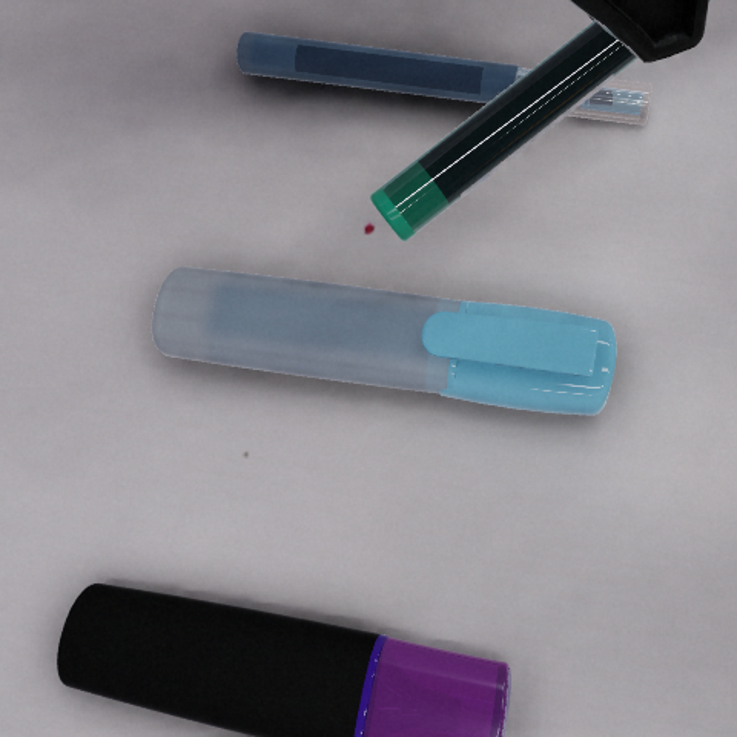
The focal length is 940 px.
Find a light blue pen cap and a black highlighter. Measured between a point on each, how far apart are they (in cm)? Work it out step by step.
Light blue pen cap: pixel (528, 350), depth ≈ 22.3 cm
Black highlighter: pixel (117, 627), depth ≈ 21.8 cm
Offset across the image ≈ 11.5 cm
Depth offset = 22.3 - 21.8 = 0.5 cm
Total distance = √(offset across the image² + depth offset²) = √(11.5² + 0.5²) = 11.5 cm
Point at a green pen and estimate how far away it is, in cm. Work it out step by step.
Pixel: (469, 145)
Opposite edges: (485, 106), (521, 151)
Size in the image = √((521 - 485)² + (151 - 106)²) = 58 px
Actual size ≈ 1.1 cm
Depth = focal length × actual size / size in the image = 940 × 1.1 / 58 = 17.8 cm
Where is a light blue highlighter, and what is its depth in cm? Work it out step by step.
Pixel: (197, 321)
Opposite edges: (153, 307), (422, 343)
Size in the image = √((422 - 153)² + (343 - 307)²) = 271 px
Actual size ≈ 7.0 cm
Depth = focal length × actual size / size in the image = 940 × 7.0 / 271 = 24.3 cm
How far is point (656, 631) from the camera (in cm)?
21.9
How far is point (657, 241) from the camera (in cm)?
24.8
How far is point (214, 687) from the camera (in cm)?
21.0
